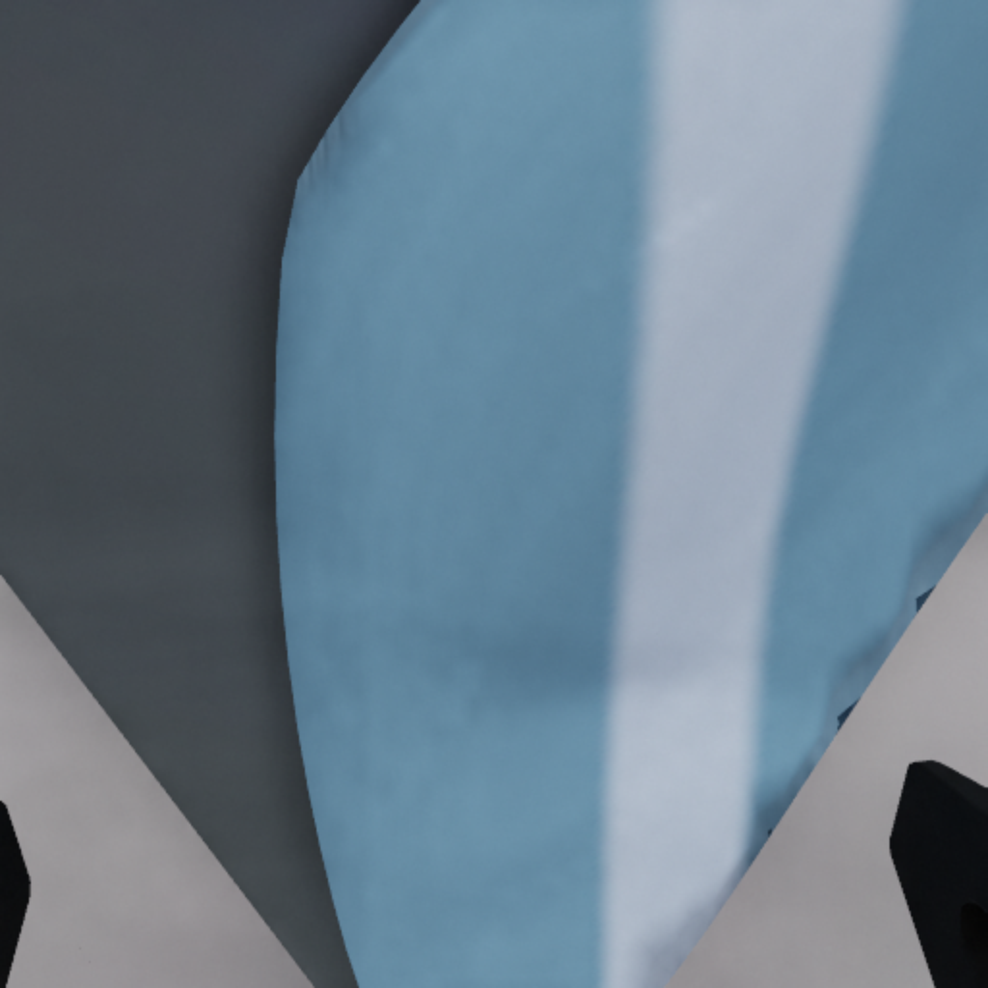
The alignment correction needed for pixel x=153, y=396 in the gripper frame is 3.0 cm left and 4.8 cm up.
Projected onto the approach axis, the distance from the fingertips to pixel x=153, y=396 comes to 1.1 cm.
Aligning the TCP with pixel x=985, y=608 requires a shift to the right.
To bring the tool in line with pixel x=823, y=911, nudge it right.
